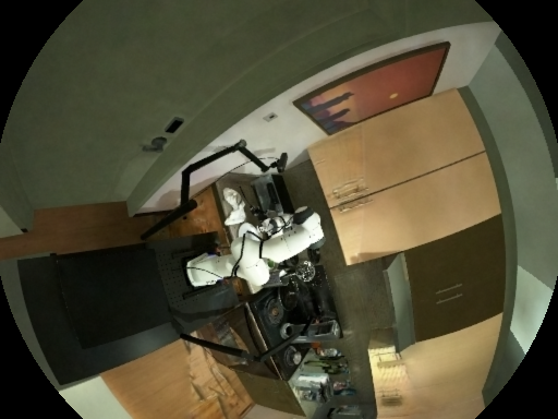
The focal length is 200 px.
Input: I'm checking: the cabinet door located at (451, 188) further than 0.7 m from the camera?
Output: yes
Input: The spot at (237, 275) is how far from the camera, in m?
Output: around 0.889 m
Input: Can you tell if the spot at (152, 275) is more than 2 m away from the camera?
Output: no
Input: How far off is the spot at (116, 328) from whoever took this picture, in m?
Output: around 0.495 m
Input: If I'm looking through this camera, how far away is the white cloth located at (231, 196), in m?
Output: around 1.339 m
